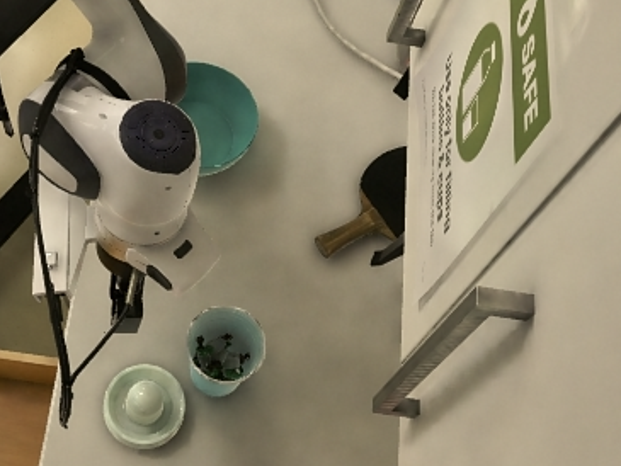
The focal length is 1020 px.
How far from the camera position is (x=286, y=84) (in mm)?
1499

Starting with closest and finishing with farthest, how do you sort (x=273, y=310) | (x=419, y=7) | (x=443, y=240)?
(x=443, y=240)
(x=419, y=7)
(x=273, y=310)

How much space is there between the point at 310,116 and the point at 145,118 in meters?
0.644

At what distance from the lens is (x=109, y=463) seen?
4.026 feet

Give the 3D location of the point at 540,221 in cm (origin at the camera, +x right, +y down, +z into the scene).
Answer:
(12.7, -0.7, 58.1)

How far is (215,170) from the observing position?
1.360 meters

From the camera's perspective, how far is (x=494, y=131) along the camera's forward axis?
673 millimetres

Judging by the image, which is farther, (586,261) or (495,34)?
(495,34)

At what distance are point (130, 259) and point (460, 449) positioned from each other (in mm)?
424

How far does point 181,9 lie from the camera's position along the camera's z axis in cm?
152.0

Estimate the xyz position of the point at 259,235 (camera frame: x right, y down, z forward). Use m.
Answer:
(-0.070, 0.003, 1.389)

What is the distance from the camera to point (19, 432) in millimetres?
1381

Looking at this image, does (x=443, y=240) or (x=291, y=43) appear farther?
(x=291, y=43)

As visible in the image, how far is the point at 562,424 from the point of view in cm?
51.5

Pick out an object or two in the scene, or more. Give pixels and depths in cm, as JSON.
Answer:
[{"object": "blue cup", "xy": [242, 327], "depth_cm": 124.1}]

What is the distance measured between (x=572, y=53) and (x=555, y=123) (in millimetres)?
39

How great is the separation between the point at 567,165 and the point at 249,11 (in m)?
1.067

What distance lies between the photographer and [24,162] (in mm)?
2309
